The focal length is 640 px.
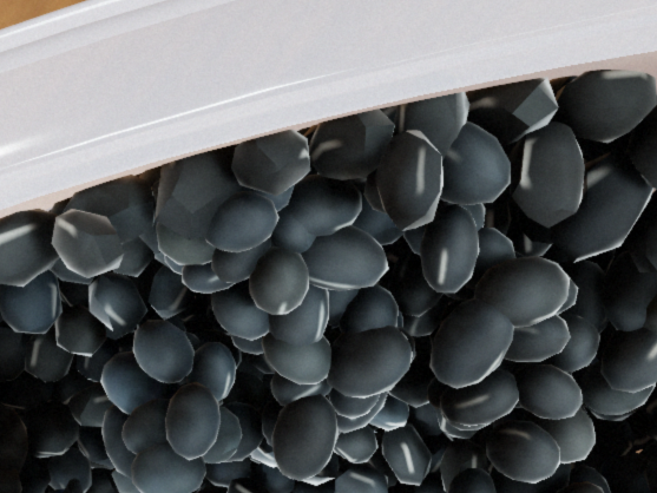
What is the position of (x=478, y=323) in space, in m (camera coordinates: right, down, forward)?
(0.018, 0.010, 0.079)

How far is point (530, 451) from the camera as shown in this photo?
8.8cm

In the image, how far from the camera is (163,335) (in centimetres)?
8.7

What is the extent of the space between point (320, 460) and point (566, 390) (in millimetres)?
34

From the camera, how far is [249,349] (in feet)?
0.293

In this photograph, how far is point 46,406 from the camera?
0.101 metres

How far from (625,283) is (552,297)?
17mm

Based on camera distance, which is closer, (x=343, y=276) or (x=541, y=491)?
(x=343, y=276)

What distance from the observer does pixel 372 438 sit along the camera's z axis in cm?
11.1

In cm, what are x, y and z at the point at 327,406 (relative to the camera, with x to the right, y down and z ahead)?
(0.0, 2.2, 8.6)

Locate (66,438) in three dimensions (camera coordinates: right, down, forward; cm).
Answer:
(-4.3, 3.2, 10.0)

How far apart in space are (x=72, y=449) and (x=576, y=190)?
8.6 cm

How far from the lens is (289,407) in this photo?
0.087 meters

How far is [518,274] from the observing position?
0.263ft

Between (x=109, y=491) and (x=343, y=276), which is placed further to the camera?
(x=109, y=491)

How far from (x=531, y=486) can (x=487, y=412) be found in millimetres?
22

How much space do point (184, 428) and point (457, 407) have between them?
0.122 ft

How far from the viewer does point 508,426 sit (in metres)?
0.091

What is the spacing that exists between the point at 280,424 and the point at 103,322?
1.24 inches

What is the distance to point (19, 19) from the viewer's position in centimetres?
10.4
